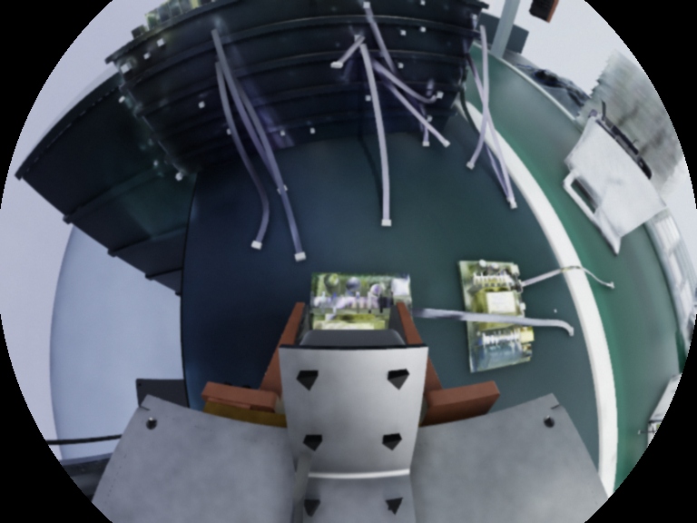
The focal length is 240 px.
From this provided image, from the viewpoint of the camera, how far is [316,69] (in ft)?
0.653

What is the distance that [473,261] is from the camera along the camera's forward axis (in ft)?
0.715

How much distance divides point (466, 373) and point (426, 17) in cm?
35.3

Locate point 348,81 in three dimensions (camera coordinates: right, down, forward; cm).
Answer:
(-0.1, -20.2, 22.1)

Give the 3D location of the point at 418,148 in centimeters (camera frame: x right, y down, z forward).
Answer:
(9.4, -15.1, 29.1)

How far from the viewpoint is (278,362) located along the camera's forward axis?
0.285 feet

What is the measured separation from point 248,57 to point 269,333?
0.268 meters

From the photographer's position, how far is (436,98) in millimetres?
255

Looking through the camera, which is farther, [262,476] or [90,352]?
[90,352]

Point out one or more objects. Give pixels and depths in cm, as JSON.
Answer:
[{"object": "loose pale cables", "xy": [378, 68], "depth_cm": 19.6}, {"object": "long cables", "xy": [269, 164], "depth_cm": 22.6}, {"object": "white housing", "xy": [594, 158], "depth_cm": 22.1}, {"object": "pale grey cable", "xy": [470, 317], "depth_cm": 15.2}]

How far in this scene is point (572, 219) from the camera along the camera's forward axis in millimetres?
252

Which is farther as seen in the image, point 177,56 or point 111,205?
point 111,205

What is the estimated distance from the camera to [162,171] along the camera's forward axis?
1.013 ft

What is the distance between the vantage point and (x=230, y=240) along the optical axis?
23.3 cm

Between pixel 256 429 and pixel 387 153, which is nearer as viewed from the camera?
pixel 256 429

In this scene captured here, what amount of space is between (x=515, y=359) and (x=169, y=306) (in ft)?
4.105

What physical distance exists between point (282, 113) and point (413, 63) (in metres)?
0.164

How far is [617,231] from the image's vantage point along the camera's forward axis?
227 millimetres
